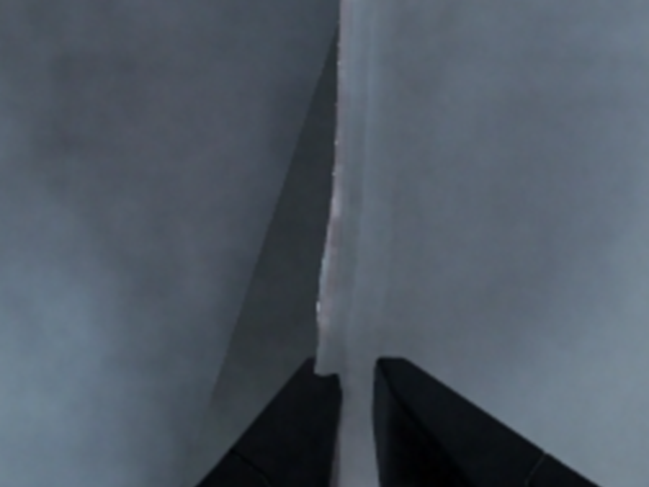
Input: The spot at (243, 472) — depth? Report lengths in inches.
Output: approx. 3 in
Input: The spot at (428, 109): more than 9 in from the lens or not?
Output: no
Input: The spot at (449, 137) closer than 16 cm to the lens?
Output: yes
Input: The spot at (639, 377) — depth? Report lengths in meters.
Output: approx. 0.17 m
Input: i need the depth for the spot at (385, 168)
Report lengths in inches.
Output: approx. 4 in
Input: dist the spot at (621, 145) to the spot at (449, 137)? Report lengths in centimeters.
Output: approx. 5 cm
